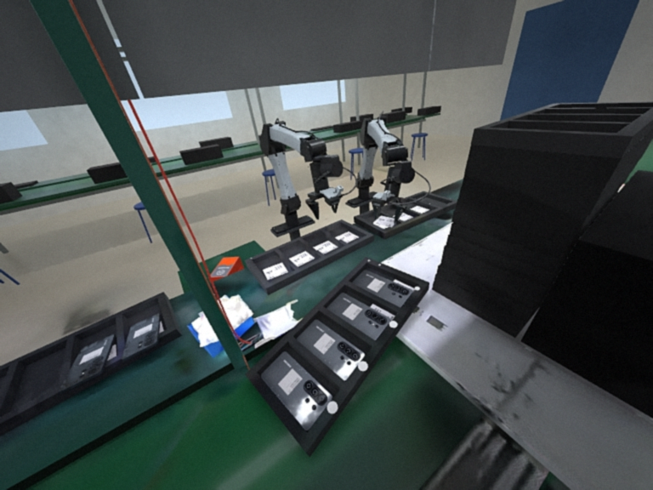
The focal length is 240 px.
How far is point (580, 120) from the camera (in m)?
0.510
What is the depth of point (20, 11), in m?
0.254
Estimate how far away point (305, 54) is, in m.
0.417
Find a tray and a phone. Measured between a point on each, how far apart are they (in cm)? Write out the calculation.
Tray: at (366, 345), depth ≈ 57.8 cm
Phone: at (340, 359), depth ≈ 55.9 cm
Difference in the image plane ≈ 6.7 cm
Depth difference = 57.8 - 55.9 = 1.9 cm
Total distance = sqrt(difference in the image plane^2 + depth difference^2) = sqrt(6.7^2 + 1.9^2) = 7.0 cm
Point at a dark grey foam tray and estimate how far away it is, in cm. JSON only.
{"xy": [333, 232], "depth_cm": 109.2}
